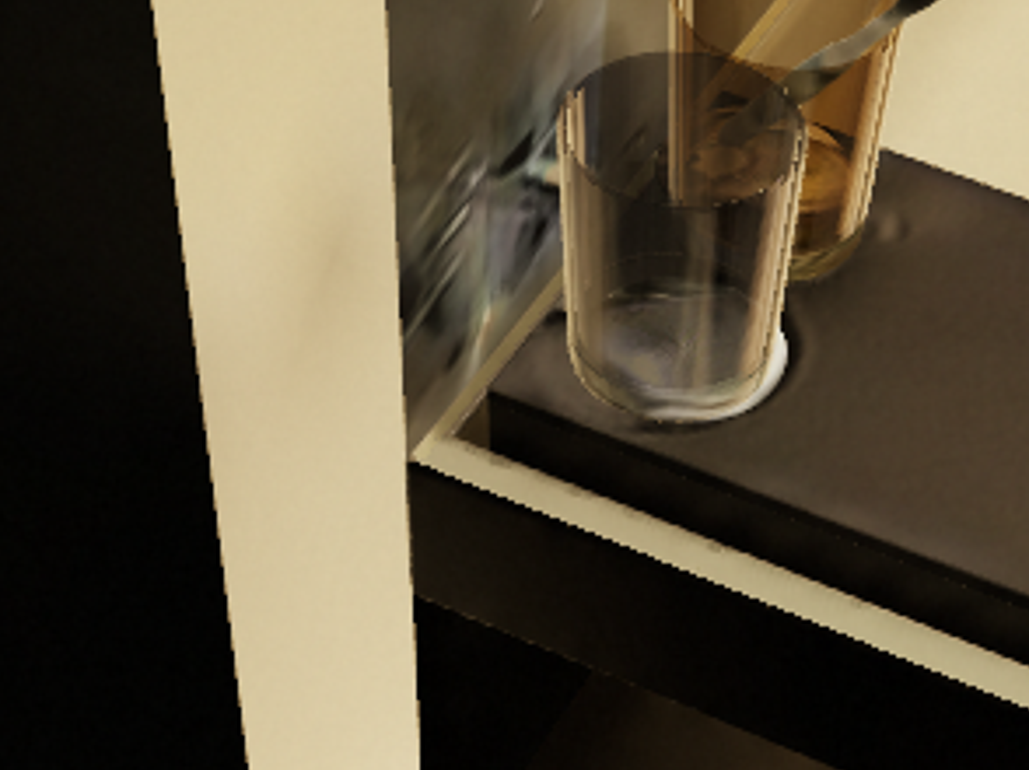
Set the gripper width for the drinking glass at pixel column 677, row 306: how wide is it, in inches?
2.8 inches
Guess how far the drinking glass at pixel column 677, row 306 is from the lens. Use inches.
32.2 inches
how long the drinking glass at pixel column 677, row 306 in real life
Use inches.
4.5 inches
